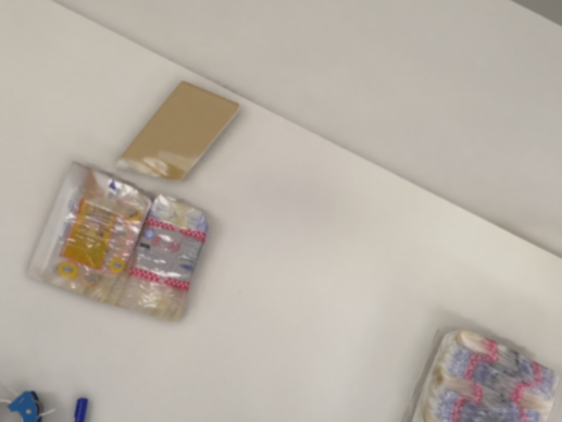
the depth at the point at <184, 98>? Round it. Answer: 1.4 meters
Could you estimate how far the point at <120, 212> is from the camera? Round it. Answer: 1.3 meters
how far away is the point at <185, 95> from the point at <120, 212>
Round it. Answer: 0.3 meters
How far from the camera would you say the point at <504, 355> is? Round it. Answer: 1.3 meters
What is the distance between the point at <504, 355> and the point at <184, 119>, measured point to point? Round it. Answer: 0.8 meters
